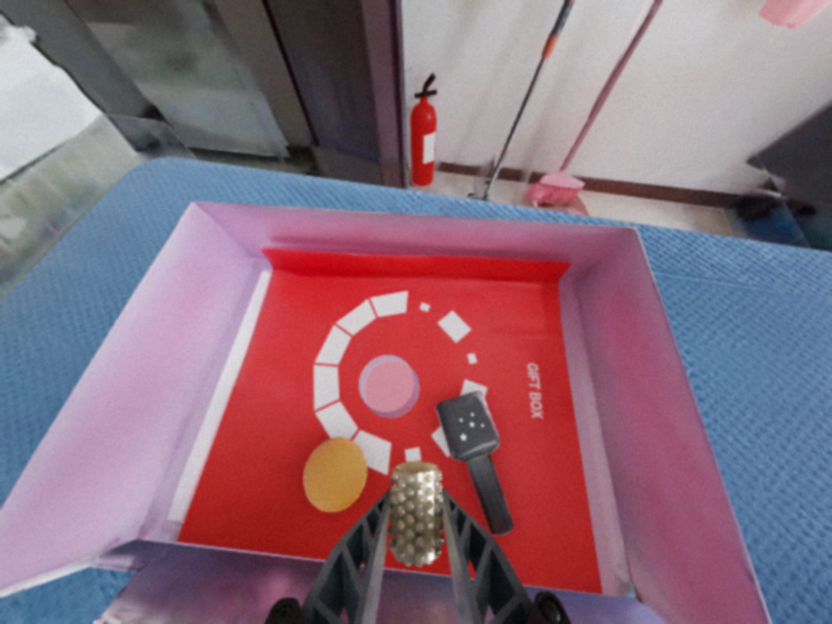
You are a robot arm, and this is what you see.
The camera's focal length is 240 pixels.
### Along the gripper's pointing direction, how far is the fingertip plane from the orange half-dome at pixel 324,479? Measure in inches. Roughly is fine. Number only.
1

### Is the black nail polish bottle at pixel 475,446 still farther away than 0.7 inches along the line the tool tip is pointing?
yes

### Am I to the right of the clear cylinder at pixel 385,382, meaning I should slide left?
yes

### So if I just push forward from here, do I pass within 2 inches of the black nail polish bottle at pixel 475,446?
yes

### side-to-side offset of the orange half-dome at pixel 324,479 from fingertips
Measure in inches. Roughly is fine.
left 2

